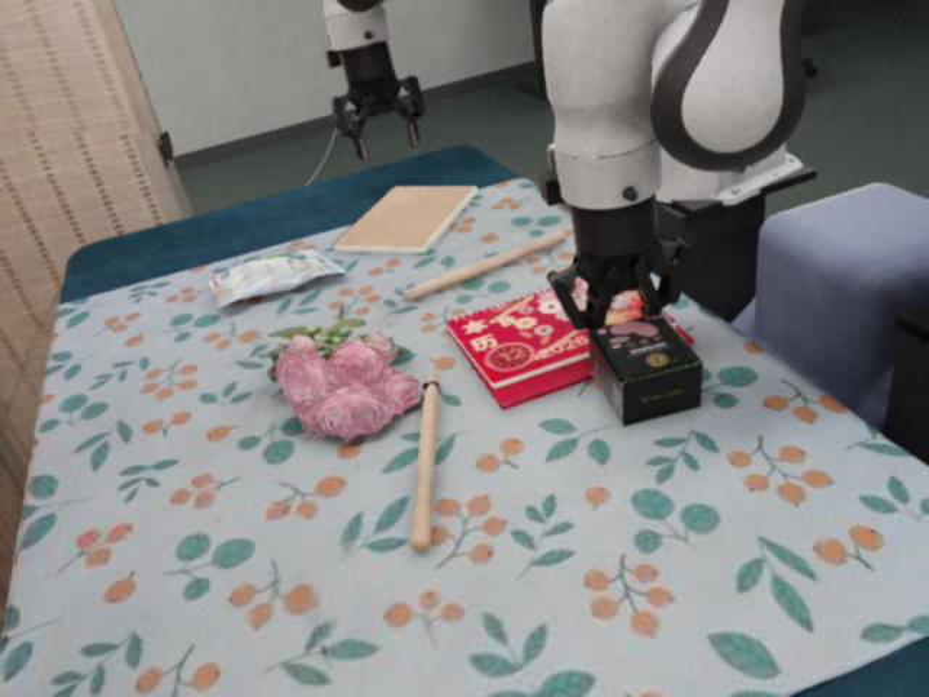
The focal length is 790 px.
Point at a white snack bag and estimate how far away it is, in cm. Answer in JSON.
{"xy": [230, 289], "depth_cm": 103.4}
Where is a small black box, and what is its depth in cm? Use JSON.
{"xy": [626, 360], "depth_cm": 70.5}
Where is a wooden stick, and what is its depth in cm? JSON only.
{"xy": [421, 529], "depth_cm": 62.3}
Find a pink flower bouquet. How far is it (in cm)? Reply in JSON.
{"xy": [359, 397], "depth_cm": 73.5}
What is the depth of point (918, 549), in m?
0.554
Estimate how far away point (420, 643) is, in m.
0.552
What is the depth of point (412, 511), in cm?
66.3
